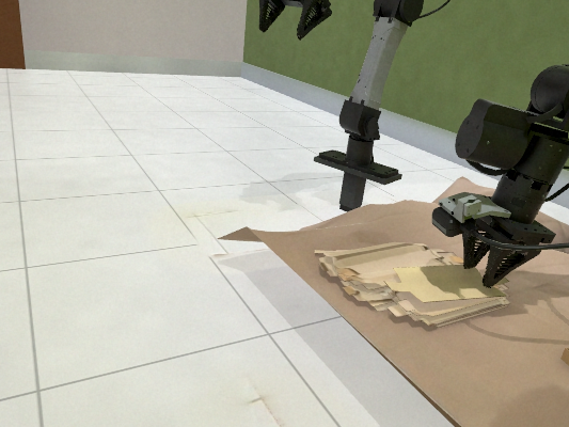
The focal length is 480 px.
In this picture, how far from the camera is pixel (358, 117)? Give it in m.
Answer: 1.094 m
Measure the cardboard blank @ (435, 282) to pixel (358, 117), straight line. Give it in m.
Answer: 0.546 m
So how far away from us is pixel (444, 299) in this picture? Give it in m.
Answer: 0.605 m
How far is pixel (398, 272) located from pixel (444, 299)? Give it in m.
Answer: 0.070 m
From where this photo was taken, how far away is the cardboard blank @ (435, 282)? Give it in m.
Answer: 0.647 m
